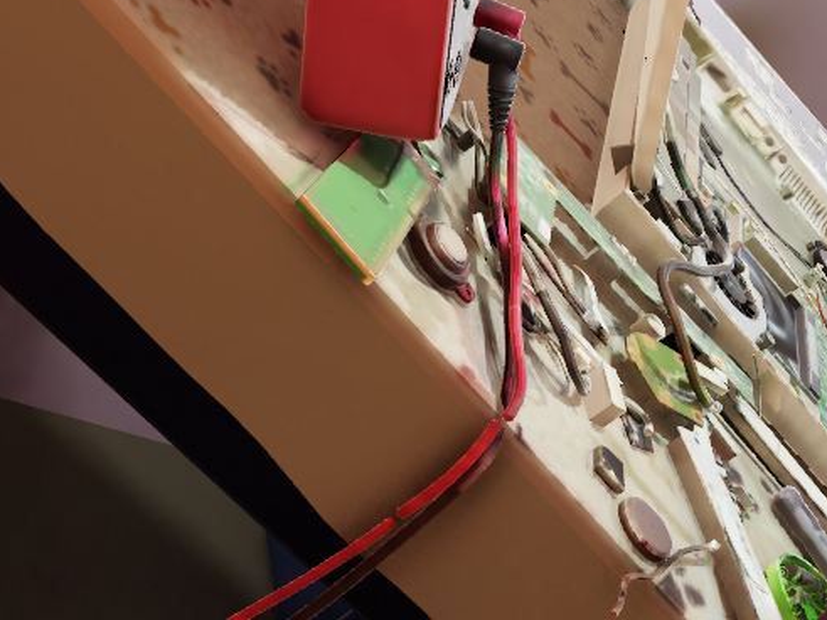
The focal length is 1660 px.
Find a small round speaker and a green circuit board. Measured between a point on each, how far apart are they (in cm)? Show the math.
Small round speaker: at (433, 245), depth ≈ 45.4 cm
Green circuit board: at (383, 179), depth ≈ 45.8 cm
Gap across the image ≈ 2.3 cm
Depth gap = 45.8 - 45.4 = 0.4 cm
Total distance = √(gap across the image² + depth gap²) = √(2.3² + 0.4²) = 2.3 cm
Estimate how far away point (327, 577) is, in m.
0.525
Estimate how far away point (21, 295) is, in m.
0.491
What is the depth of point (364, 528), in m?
0.458
